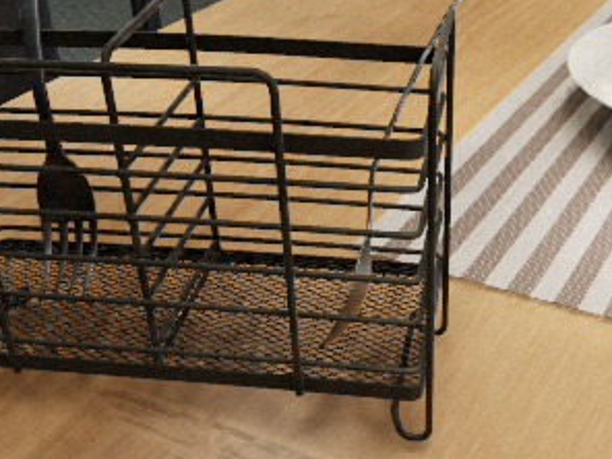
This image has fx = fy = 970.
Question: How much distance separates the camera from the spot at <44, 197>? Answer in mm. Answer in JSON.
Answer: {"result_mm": 401}

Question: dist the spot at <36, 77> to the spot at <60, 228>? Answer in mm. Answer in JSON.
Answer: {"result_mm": 61}

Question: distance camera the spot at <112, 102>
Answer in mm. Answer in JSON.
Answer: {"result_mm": 302}

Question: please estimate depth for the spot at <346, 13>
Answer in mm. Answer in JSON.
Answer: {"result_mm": 783}

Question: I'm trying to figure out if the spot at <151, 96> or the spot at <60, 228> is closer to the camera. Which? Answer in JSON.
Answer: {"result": "spot at <60, 228>"}

